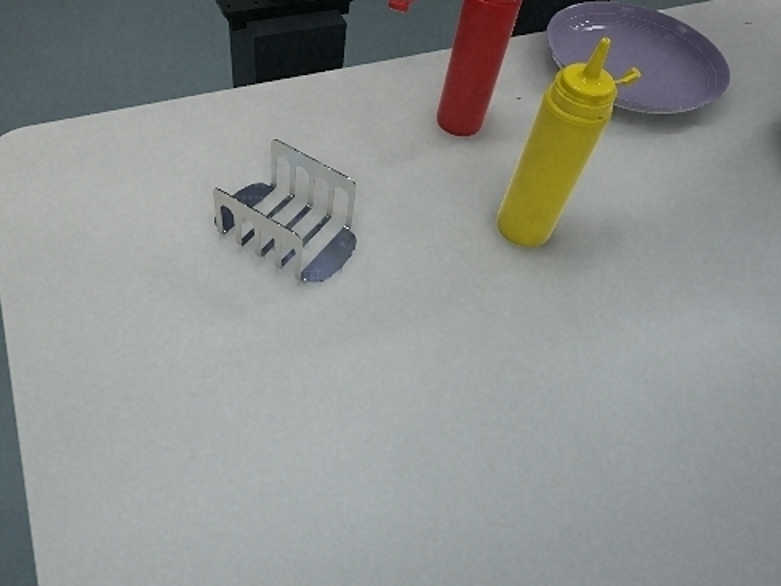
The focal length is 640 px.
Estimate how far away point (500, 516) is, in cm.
39.3
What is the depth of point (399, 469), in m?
0.406
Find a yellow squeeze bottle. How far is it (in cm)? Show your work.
Location: (543, 192)
Endpoints: (520, 158), (577, 180)
Apparent span = sqrt((577 - 520)^2 + (180 - 158)^2) = 61 px
Real span: about 4.5 cm
Distance from the camera = focal length * real span / apparent span = 640 * 4.5 / 61 = 47.2 cm
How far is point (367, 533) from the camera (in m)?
0.380
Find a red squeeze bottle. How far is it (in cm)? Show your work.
Location: (484, 36)
Endpoints: (451, 55), (500, 67)
Apparent span = sqrt((500 - 451)^2 + (67 - 55)^2) = 50 px
Real span: about 4.4 cm
Distance from the camera = focal length * real span / apparent span = 640 * 4.4 / 50 = 56.3 cm
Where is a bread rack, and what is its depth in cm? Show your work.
Location: (314, 167)
Endpoints: (261, 257), (318, 161)
Apparent span = sqrt((318 - 261)^2 + (257 - 161)^2) = 112 px
Real span: about 8.7 cm
Distance from the camera = focal length * real span / apparent span = 640 * 8.7 / 112 = 49.7 cm
